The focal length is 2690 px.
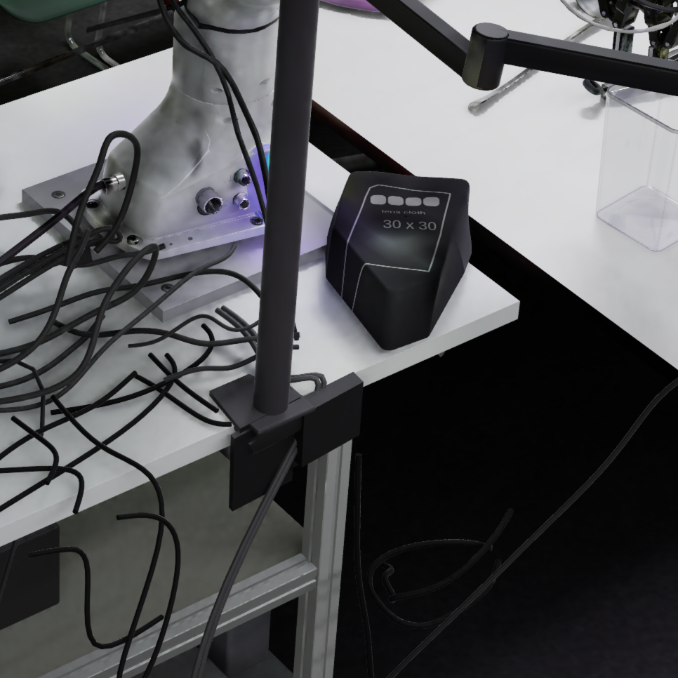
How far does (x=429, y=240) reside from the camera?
8.980ft

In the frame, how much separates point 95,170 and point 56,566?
1.433ft

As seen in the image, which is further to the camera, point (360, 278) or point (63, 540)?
point (63, 540)

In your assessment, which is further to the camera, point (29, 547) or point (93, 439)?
point (29, 547)

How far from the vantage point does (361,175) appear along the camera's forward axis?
2.822 meters

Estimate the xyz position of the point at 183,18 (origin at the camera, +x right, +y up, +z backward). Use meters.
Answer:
(-0.154, 0.317, -2.666)

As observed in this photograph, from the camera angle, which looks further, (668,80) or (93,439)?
(93,439)

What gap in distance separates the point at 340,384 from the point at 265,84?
0.327m

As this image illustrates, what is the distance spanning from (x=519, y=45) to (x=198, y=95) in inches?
25.31

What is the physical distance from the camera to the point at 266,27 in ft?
8.824

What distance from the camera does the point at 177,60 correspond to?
2745mm

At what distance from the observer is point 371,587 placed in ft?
9.193

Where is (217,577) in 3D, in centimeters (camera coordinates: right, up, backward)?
(-12.9, -25.3, -287.0)

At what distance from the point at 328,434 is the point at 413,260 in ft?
0.648

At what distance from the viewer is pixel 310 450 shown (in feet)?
8.715

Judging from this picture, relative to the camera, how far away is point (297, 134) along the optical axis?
241.4 centimetres

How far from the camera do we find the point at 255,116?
2762mm
